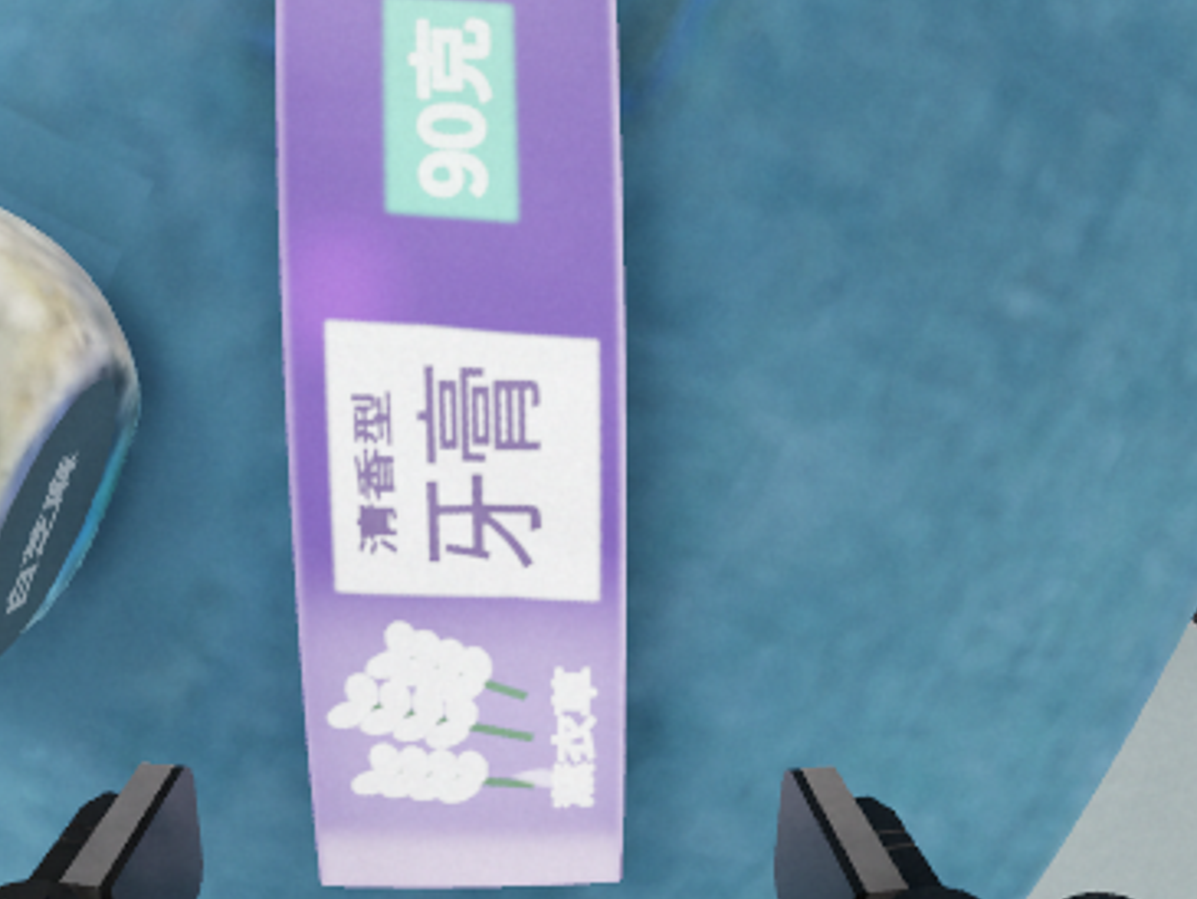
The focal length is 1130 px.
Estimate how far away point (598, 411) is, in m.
0.19
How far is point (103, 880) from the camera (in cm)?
11.5
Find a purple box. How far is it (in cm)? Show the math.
Location: (385, 67)
Edge pixels: (285, 383), (625, 376)
Span in pixels = sqrt((625 - 285)^2 + (383 - 376)^2) = 340 px
Physical span ≈ 5.8 cm
Depth = focal length * physical span / span in pixels = 1130 * 5.8 / 340 = 19.3 cm
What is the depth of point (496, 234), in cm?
18.9
